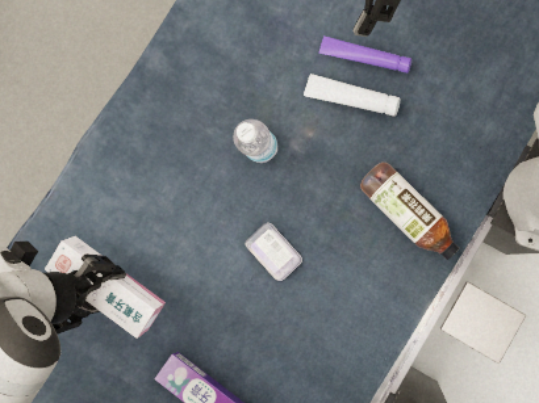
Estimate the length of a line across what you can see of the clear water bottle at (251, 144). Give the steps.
Real size: about 5.8 cm
Edges: (243, 153), (268, 128)
Size in the image = sqrt((268 - 243)^2 + (153 - 128)^2) = 35 px
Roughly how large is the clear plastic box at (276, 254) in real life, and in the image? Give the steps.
Real size: about 9.5 cm
Edges: (255, 231), (291, 271)
Size in the image = sqrt((291 - 255)^2 + (271 - 231)^2) = 54 px
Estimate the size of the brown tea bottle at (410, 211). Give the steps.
Real size: about 18.4 cm
Edges: (369, 170), (446, 247)
Size in the image = sqrt((446 - 369)^2 + (247 - 170)^2) = 109 px
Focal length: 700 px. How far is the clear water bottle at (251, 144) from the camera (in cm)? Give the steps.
Distance = focal length * real size / size in the image = 700 * 5.8 / 35 = 116.0 cm
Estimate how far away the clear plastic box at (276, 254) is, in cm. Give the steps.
Distance = focal length * real size / size in the image = 700 * 9.5 / 54 = 123.1 cm
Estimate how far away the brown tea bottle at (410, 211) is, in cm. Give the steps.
Distance = focal length * real size / size in the image = 700 * 18.4 / 109 = 118.2 cm
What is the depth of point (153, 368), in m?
1.254
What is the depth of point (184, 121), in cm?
130.9
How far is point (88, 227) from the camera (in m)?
1.301
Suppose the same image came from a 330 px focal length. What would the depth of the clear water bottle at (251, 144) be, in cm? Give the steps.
Distance = focal length * real size / size in the image = 330 * 5.8 / 35 = 54.7 cm
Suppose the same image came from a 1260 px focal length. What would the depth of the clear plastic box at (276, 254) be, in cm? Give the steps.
Distance = focal length * real size / size in the image = 1260 * 9.5 / 54 = 221.7 cm
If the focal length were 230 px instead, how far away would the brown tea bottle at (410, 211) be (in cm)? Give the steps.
Distance = focal length * real size / size in the image = 230 * 18.4 / 109 = 38.8 cm
